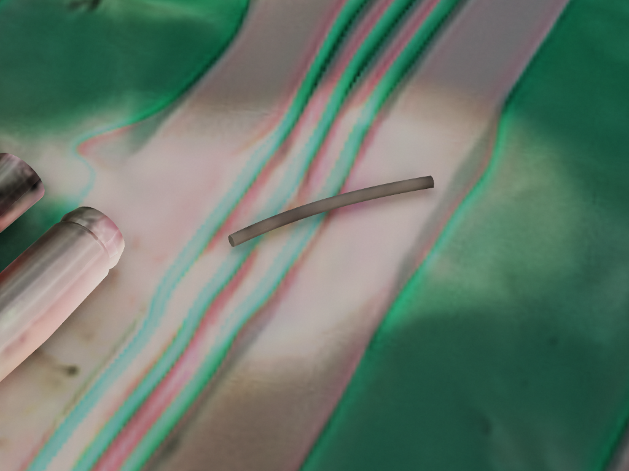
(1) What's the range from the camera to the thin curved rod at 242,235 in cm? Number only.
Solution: 51.9
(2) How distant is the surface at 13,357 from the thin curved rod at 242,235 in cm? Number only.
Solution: 8.0
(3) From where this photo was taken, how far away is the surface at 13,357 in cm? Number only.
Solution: 47.4
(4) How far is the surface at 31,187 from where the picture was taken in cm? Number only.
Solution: 50.5
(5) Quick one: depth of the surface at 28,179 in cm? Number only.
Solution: 50.4
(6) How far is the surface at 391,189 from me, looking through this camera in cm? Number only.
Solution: 53.3
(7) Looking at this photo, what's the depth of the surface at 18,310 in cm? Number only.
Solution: 47.6
